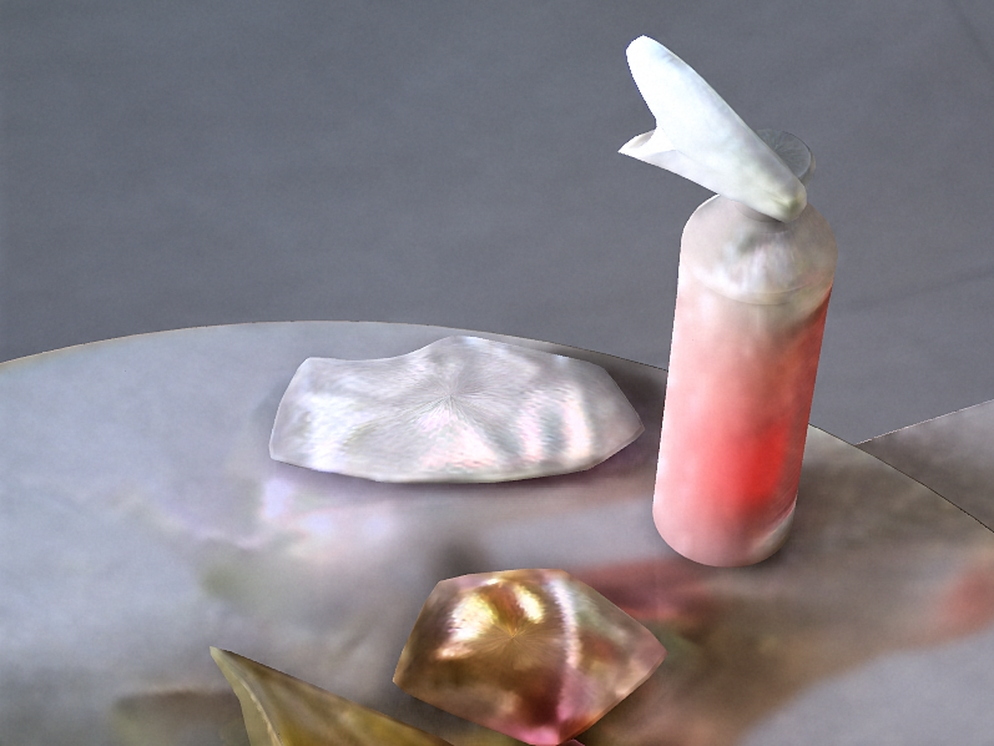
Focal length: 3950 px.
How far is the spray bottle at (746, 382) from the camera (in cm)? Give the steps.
True span ≈ 5.2 cm
Edge pixels: (668, 374), (814, 390)
Apparent span = √((814 − 668)² + (390 − 374)²) = 147 px
Distance = focal length × true span ÷ apparent span = 3950 × 5.2 ÷ 147 = 139.7 cm
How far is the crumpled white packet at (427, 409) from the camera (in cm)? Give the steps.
True span ≈ 13.2 cm
Edge pixels: (276, 413), (631, 404)
Apparent span = √((631 − 276)² + (413 − 404)²) = 355 px
Distance = focal length × true span ÷ apparent span = 3950 × 13.2 ÷ 355 = 146.9 cm
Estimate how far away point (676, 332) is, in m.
1.379
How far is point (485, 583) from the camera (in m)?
1.412
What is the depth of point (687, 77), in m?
1.320
